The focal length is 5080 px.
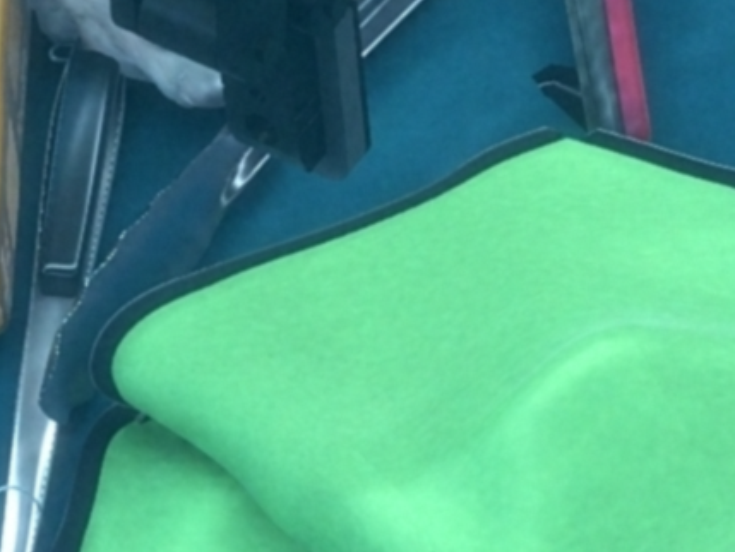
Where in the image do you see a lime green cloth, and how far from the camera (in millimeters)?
[490, 396], 1048 millimeters

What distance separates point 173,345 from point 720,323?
0.118m

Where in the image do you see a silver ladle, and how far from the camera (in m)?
[93,124], 1.165 m

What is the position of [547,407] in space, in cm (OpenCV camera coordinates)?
(3.7, 2.7, 103.4)

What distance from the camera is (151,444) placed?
111.6cm

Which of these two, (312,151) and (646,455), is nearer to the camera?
(312,151)

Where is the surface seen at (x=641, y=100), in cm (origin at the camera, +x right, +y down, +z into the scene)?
(6.2, -4.0, 115.5)

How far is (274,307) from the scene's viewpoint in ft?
3.607

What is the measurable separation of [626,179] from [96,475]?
0.439 feet

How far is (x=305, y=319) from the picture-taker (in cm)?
109.5

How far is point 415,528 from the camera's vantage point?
40.80 inches

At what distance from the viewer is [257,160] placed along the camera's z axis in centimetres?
116.4

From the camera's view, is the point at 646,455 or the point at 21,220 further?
the point at 21,220

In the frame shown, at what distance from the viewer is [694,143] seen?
117.2 centimetres

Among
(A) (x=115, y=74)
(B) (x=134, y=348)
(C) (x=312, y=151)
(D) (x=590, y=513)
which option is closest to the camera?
(C) (x=312, y=151)

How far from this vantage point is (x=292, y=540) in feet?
3.554

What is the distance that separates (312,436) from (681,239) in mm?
98

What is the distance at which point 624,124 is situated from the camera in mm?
1149

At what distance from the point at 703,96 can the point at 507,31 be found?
0.050 m
